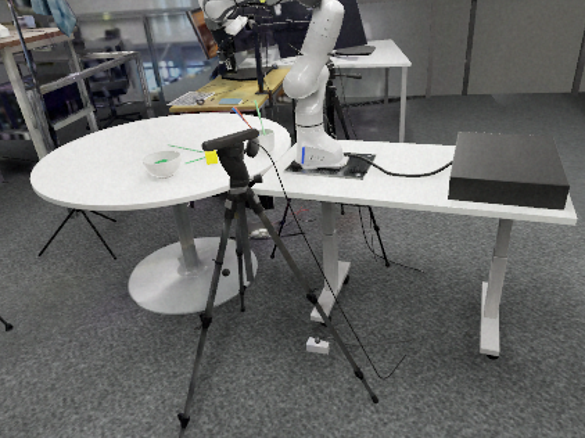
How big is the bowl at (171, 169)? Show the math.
Actual size ≈ 13.8 cm
Edges: (144, 164), (180, 164)
Size in pixels = 180 − 144 = 36 px
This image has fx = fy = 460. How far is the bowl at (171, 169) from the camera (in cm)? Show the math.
Depth = focal length × actual size ÷ size in pixels = 460 × 13.8 ÷ 36 = 176.3 cm
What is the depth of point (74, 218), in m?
3.260
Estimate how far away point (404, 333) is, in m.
2.048
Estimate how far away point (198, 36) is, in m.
3.462
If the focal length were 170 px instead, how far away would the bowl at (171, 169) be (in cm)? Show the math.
Depth = focal length × actual size ÷ size in pixels = 170 × 13.8 ÷ 36 = 65.2 cm
